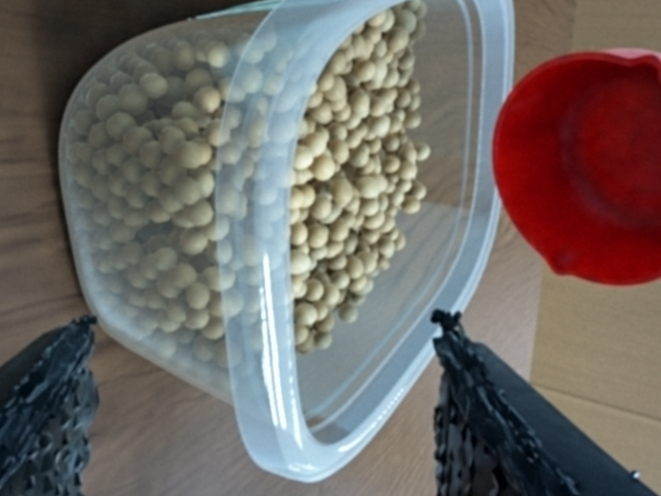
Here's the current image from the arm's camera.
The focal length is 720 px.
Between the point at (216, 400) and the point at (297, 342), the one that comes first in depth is the point at (297, 342).
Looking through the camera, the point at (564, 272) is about 22.0cm away.
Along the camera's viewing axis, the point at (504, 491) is 6.8cm out.
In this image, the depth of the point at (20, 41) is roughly 15.9cm.
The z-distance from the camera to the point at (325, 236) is 20.2cm.
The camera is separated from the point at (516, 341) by 74.1cm.
